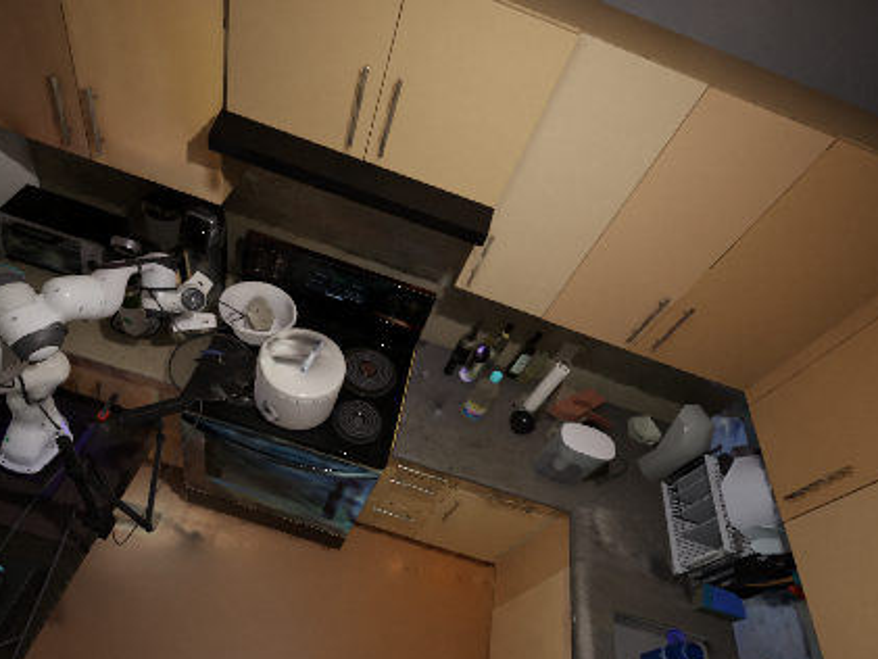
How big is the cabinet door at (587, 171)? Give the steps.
Actual span: about 75.1 cm
Edge pixels: (519, 310), (645, 56)
Span in pixels = sqrt((645 - 519)^2 + (310 - 56)^2) = 284 px
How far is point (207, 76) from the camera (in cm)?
135.0
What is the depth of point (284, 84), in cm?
131.0
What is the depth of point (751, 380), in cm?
174.7
